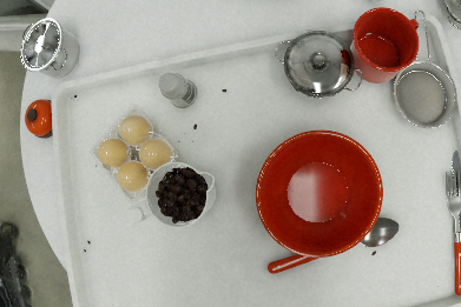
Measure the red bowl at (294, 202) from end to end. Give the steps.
Physical span ≈ 16.2 cm
Edge pixels: (319, 130), (319, 257)
Apparent span = 257 − 130 = 127 px
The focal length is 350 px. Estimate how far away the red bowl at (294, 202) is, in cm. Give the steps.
Distance = focal length × physical span / apparent span = 350 × 16.2 / 127 = 44.6 cm
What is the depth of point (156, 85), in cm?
55.2
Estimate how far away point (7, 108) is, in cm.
147.5
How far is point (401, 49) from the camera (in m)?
0.474
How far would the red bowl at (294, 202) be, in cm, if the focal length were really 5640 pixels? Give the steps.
Distance = focal length × physical span / apparent span = 5640 × 16.2 / 127 = 719.4 cm
